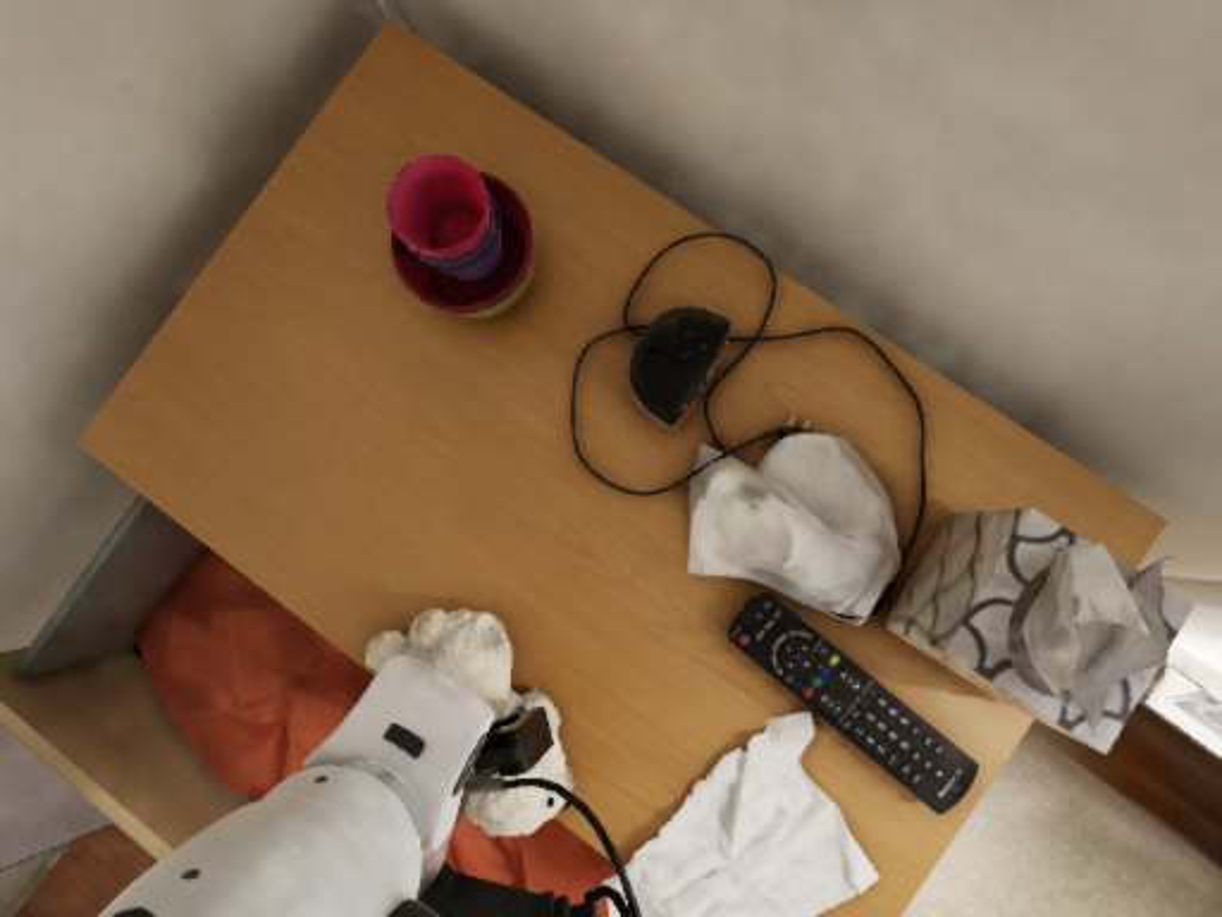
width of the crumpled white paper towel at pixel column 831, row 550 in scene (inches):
6.8
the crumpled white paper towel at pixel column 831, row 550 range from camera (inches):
21.4
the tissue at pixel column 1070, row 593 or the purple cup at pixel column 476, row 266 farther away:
purple cup
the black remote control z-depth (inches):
22.2
